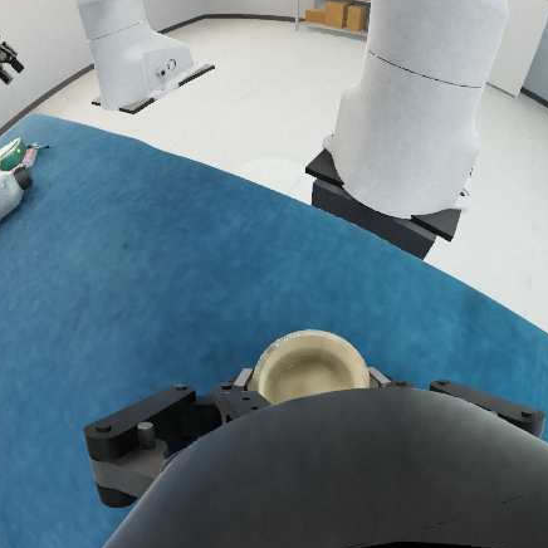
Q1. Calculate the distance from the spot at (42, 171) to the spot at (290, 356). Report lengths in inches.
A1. 18.8

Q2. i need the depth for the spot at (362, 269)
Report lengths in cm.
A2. 25.0

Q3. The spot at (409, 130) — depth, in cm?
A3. 21.0

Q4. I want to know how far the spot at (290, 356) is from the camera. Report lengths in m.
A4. 0.170

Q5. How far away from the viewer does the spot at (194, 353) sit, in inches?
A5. 8.6

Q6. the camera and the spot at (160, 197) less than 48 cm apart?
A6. yes

